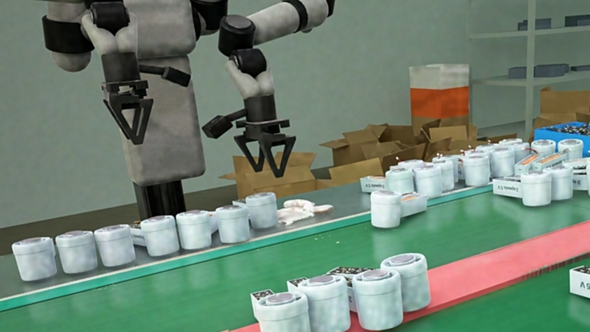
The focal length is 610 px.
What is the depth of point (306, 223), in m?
1.196
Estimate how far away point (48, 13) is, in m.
1.240
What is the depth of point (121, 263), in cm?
101.6
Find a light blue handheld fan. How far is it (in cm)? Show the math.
Pixel: (264, 211)
Edge pixels: (253, 194), (258, 228)
Span in the image = √((258 − 253)² + (228 − 194)²) = 34 px
Physical span ≈ 6.5 cm
Distance = focal length × physical span ÷ span in the image = 610 × 6.5 ÷ 34 = 116.6 cm
